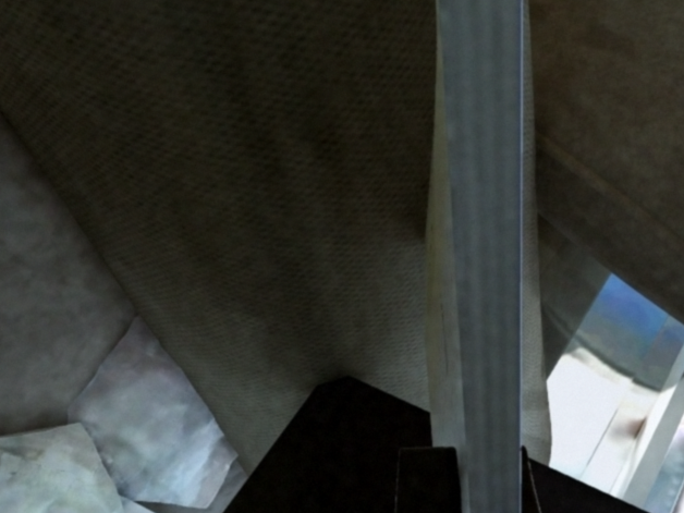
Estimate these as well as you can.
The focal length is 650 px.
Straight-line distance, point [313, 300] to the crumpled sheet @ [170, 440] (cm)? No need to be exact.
Roughly 16 centimeters

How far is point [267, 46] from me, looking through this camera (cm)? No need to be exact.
Roughly 22 centimeters

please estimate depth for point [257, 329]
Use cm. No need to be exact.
Roughly 31 centimeters

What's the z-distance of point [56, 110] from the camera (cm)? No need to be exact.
Roughly 25 centimeters

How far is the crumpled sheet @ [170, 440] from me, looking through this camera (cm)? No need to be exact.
Roughly 39 centimeters

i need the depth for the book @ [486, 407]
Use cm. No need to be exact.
Roughly 4 centimeters

